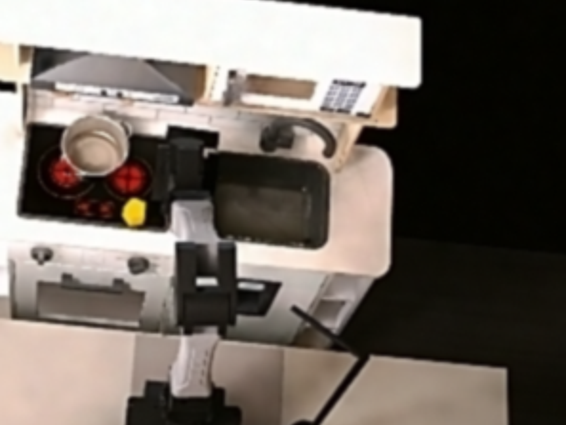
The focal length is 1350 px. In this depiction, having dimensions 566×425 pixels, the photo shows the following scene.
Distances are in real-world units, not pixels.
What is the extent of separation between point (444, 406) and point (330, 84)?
0.693 metres

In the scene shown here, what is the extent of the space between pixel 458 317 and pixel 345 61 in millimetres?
1064

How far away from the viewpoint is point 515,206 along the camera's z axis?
10.610ft

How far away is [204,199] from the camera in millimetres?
2193

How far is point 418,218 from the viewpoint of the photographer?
3.179 meters

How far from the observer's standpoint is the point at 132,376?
8.078ft

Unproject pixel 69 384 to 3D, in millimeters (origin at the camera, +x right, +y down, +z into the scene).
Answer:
(-389, 313, 2442)

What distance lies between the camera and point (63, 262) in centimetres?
252.2

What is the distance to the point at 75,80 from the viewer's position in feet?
7.310

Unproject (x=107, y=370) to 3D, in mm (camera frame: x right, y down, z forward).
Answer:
(-322, 290, 2465)

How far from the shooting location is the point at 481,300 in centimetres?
312.7

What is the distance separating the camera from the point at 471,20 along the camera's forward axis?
11.243ft

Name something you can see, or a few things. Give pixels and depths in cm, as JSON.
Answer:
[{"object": "silver pot", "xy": [103, 141], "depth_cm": 250.9}, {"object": "microwave door", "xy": [277, 88], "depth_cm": 225.7}]
